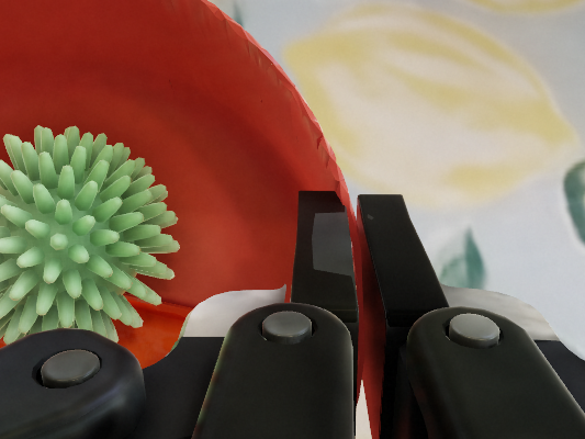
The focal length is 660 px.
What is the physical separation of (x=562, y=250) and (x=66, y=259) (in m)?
0.143

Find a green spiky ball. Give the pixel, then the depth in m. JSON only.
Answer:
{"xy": [90, 226], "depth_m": 0.112}

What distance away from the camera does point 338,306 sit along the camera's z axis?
0.070m

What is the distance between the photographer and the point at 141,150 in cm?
15.5

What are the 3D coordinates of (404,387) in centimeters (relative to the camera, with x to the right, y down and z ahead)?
(1.1, 1.7, 6.7)

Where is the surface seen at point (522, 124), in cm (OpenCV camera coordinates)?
(7.2, -3.0, 20.7)

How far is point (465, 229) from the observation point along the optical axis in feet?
0.647

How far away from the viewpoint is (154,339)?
0.156 metres

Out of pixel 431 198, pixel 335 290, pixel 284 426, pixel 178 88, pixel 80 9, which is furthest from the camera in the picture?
pixel 431 198

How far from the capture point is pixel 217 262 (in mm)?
148

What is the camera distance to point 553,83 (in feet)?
0.691

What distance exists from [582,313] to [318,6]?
0.127 meters

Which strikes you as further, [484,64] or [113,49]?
[484,64]

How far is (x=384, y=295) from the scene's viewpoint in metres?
0.073

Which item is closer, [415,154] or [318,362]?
[318,362]

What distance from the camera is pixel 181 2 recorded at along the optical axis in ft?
0.361

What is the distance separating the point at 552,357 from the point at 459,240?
13.3cm

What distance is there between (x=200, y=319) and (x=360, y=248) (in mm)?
29
